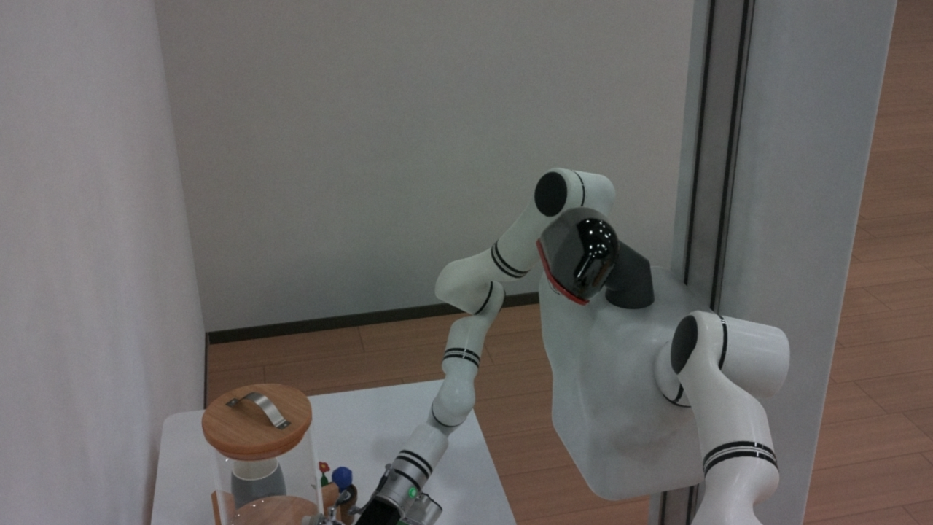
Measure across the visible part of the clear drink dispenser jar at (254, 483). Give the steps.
Physical span ≈ 14.6 cm
Opposite edges: (216, 491), (319, 472)
Span in pixels = √((319 - 216)² + (491 - 472)²) = 105 px
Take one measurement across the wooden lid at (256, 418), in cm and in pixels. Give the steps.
Physical span ≈ 15.0 cm
Opposite edges: (202, 428), (311, 410)
Span in pixels = √((311 - 202)² + (428 - 410)²) = 110 px
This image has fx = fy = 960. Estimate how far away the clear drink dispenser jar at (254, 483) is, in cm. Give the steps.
Distance from the camera = focal length · physical span / span in pixels = 960 · 14.6 / 105 = 133.5 cm
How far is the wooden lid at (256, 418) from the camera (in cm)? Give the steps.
Distance from the camera = focal length · physical span / span in pixels = 960 · 15.0 / 110 = 130.9 cm
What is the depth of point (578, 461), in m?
1.33
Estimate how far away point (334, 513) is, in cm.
140.0
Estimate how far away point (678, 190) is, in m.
1.33
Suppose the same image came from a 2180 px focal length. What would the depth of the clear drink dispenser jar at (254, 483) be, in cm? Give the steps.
Distance from the camera = focal length · physical span / span in pixels = 2180 · 14.6 / 105 = 303.1 cm
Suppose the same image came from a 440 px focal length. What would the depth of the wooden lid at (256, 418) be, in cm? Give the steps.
Distance from the camera = focal length · physical span / span in pixels = 440 · 15.0 / 110 = 60.0 cm
